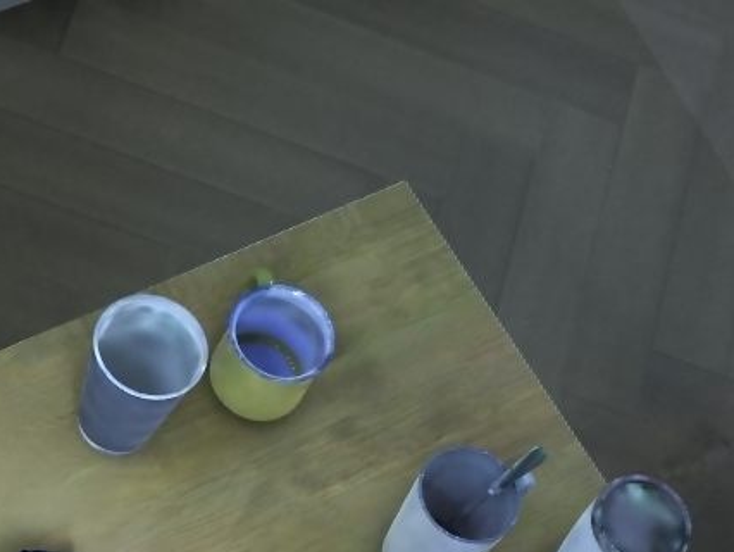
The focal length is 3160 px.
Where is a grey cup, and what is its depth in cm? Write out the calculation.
Pixel: (128, 401)
Edge pixels: (88, 364), (192, 386)
Size in pixels = √((192 − 88)² + (386 − 364)²) = 106 px
Actual size ≈ 8.5 cm
Distance from the camera = focal length × actual size / size in pixels = 3160 × 8.5 / 106 = 253.4 cm
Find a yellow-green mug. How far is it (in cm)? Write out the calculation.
Pixel: (302, 335)
Edge pixels: (240, 415), (301, 291)
Size in pixels = √((301 − 240)² + (415 − 291)²) = 138 px
Actual size ≈ 11.4 cm
Distance from the camera = focal length × actual size / size in pixels = 3160 × 11.4 / 138 = 261.0 cm
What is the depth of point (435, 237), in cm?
272.8
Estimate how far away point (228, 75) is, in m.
3.560
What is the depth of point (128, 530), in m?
2.528
